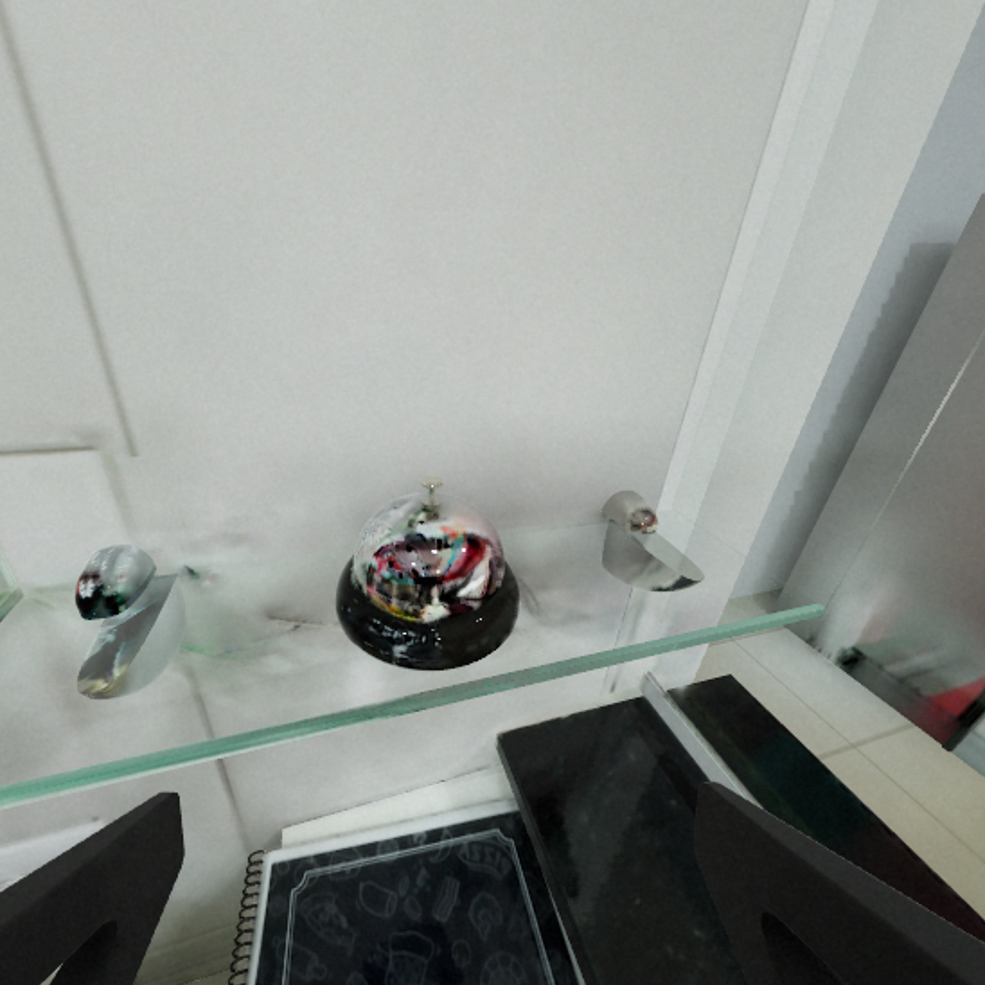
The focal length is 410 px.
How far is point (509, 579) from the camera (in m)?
0.20
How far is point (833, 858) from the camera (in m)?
0.05
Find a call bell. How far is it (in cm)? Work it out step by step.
Pixel: (425, 556)
Edges: (364, 524), (492, 652)
Span in pixels = sqrt((492 - 364)**2 + (652 - 524)**2) = 181 px
True span ~ 7.8 cm
Distance from the camera = focal length * true span / span in pixels = 410 * 7.8 / 181 = 17.7 cm
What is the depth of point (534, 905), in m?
0.30
